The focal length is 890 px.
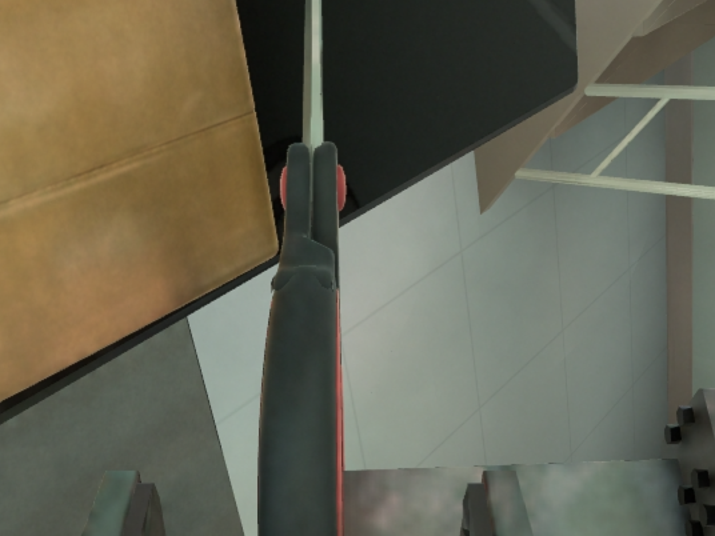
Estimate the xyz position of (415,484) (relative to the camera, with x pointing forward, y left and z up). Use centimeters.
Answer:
(16.9, -1.1, -4.1)

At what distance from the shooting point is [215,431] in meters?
0.985

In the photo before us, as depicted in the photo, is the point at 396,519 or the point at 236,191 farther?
the point at 236,191

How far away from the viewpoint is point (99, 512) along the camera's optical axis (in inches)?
4.03

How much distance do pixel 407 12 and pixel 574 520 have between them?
31.8 centimetres

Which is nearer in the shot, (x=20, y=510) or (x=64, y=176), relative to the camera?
(x=64, y=176)

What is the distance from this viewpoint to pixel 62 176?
202 millimetres

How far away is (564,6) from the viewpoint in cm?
54.5

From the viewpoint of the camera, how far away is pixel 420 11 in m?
0.440

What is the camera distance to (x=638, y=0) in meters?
1.520

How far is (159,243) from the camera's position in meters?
0.226

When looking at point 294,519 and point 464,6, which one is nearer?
point 294,519

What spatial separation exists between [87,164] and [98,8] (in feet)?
0.116

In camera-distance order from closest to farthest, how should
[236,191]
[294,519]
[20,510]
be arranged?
[294,519], [236,191], [20,510]

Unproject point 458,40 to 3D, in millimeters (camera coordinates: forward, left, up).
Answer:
(467, -52, 118)

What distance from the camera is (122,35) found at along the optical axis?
0.208 metres

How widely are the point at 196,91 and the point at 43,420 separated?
26.23 inches

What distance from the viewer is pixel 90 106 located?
205 millimetres

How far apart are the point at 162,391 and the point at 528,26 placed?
1.863 feet

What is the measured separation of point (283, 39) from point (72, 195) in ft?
0.619

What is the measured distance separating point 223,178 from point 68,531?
2.365 feet

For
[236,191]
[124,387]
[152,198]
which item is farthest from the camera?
[124,387]

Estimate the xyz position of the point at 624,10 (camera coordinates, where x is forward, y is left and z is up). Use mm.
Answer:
(1541, -459, 443)
